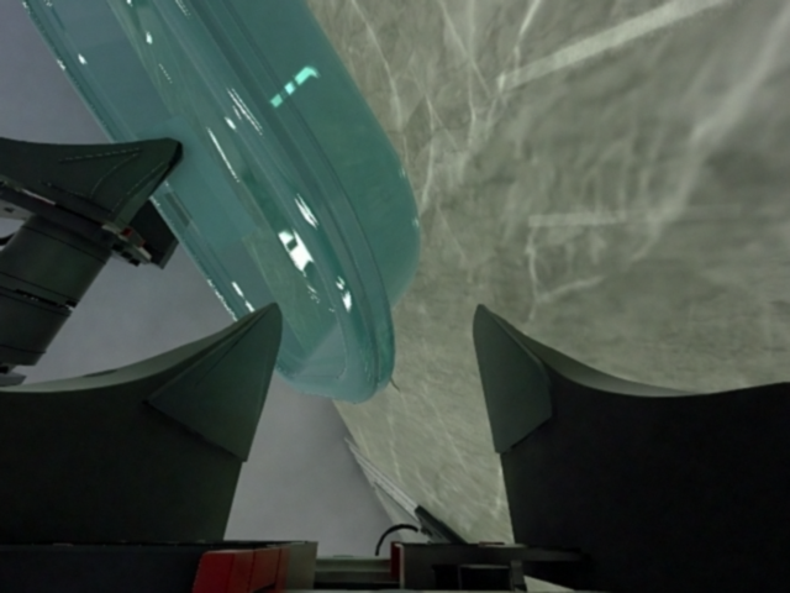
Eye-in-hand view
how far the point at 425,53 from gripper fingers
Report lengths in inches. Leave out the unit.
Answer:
3.7
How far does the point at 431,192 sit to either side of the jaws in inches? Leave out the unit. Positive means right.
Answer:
+0.9
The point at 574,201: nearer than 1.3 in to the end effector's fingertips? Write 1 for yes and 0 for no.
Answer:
0
